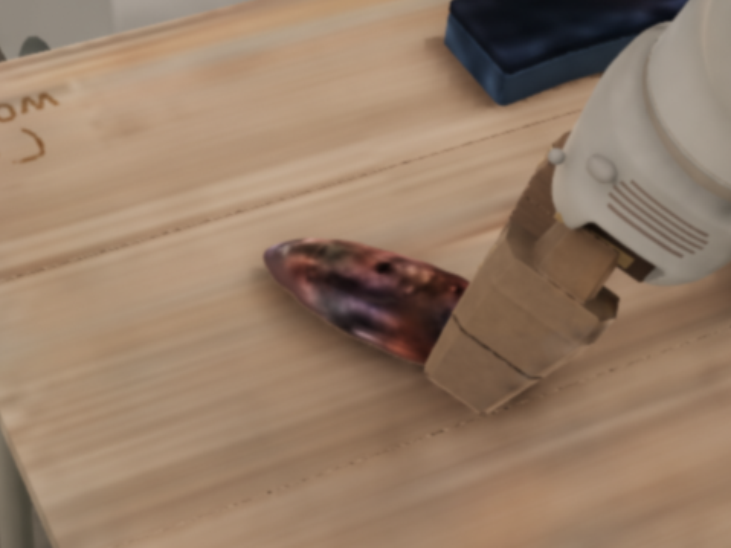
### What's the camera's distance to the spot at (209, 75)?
It's roughly 909 millimeters from the lens.

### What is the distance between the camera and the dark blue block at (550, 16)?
It's roughly 917 millimeters from the lens.

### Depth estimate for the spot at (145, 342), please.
782 millimeters.

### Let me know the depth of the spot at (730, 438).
Around 775 millimeters.

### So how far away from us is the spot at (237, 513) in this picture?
Roughly 724 millimeters from the viewpoint.

